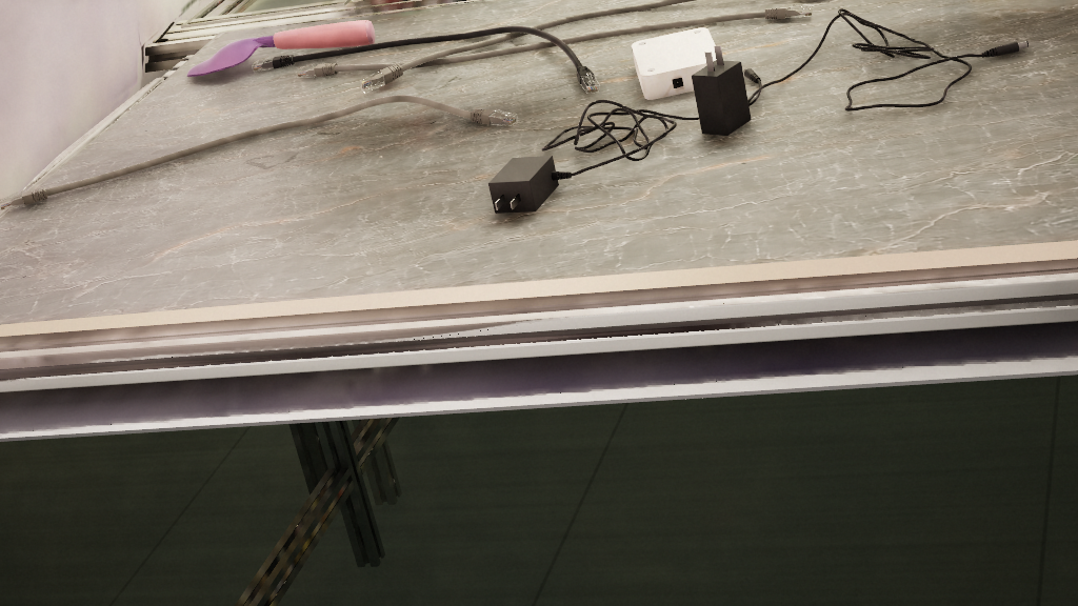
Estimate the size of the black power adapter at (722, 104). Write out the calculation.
True size ≈ 6.0 cm
Endpoints: (714, 61), (728, 134)
Size in pixels = sqrt((728 - 714)^2 + (134 - 61)^2) = 74 px
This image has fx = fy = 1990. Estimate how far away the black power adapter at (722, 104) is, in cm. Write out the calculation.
Distance from the camera = focal length * true size / size in pixels = 1990 * 6.0 / 74 = 161.4 cm
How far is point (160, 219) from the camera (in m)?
1.664
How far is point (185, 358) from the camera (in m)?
1.467
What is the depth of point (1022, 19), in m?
1.663
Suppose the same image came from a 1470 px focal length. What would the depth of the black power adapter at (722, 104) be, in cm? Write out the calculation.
Distance from the camera = focal length * true size / size in pixels = 1470 * 6.0 / 74 = 119.2 cm
